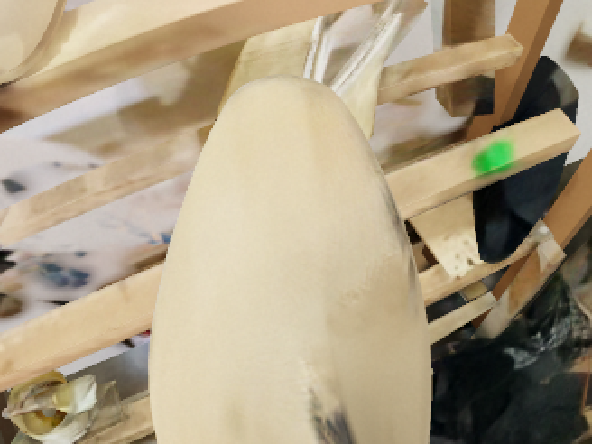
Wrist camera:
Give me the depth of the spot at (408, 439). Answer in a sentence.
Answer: In this image, the depth of the spot at (408, 439) is roughly 13 cm.
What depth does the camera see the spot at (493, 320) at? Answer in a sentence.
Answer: Looking through the camera, the spot at (493, 320) is about 95 cm away.
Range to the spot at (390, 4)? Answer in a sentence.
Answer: Along the camera's viewing axis, the spot at (390, 4) is 55 cm out.
